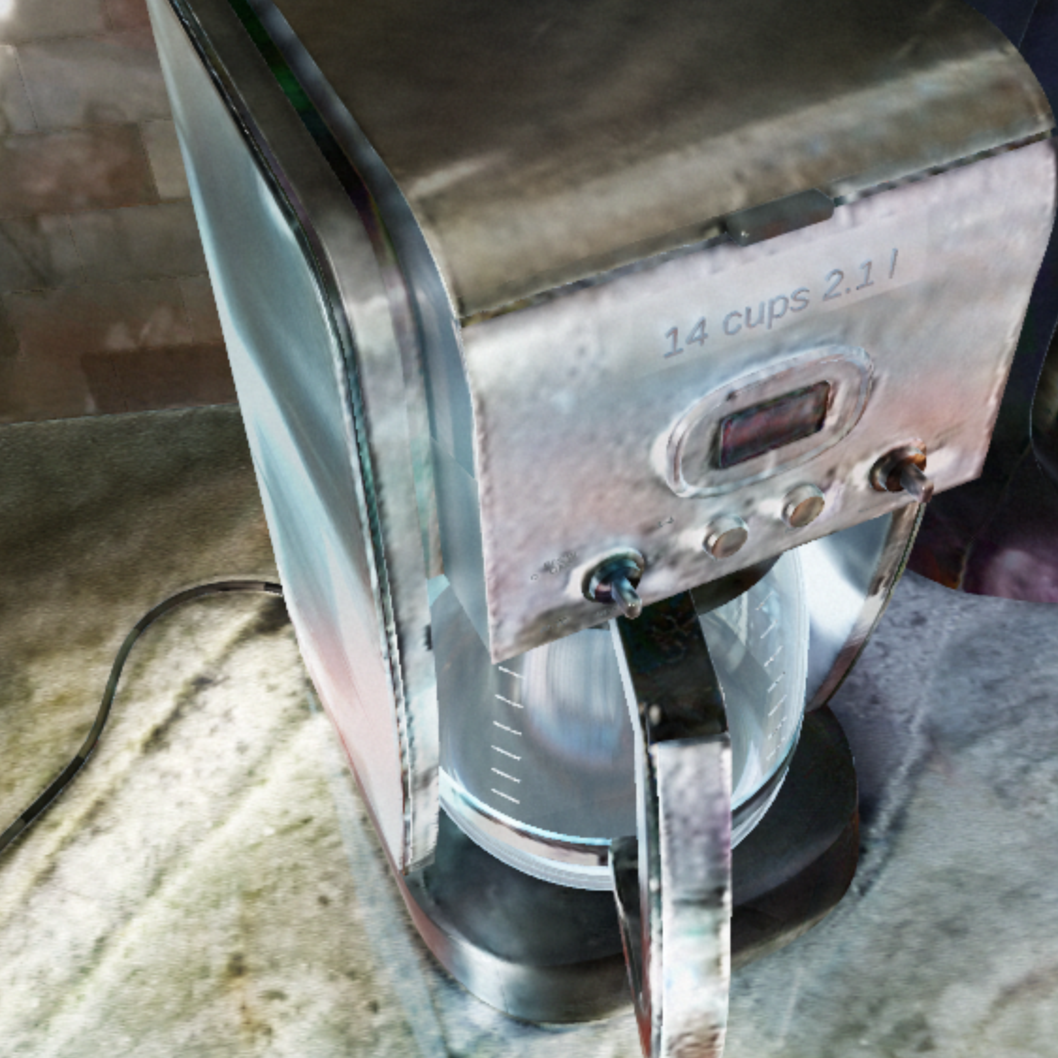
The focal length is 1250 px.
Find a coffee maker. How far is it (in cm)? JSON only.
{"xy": [753, 262], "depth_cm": 27.5}
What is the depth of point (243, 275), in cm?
38.0
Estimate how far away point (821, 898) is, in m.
0.48
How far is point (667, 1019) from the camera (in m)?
0.37
